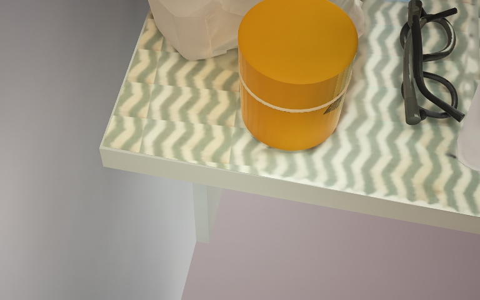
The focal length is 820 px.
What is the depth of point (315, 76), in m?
0.653
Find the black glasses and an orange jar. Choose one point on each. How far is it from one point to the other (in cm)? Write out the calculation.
Black glasses: pixel (414, 50), depth ~ 77.4 cm
Orange jar: pixel (280, 137), depth ~ 72.2 cm
Gap in the image plane ~ 15.2 cm
Depth gap = 77.4 - 72.2 = 5.2 cm
Straight-line distance = sqrt(gap in the image plane**2 + depth gap**2) = sqrt(15.2**2 + 5.2**2) = 16.1 cm
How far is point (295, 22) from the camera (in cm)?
68.4
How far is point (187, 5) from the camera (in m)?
0.742
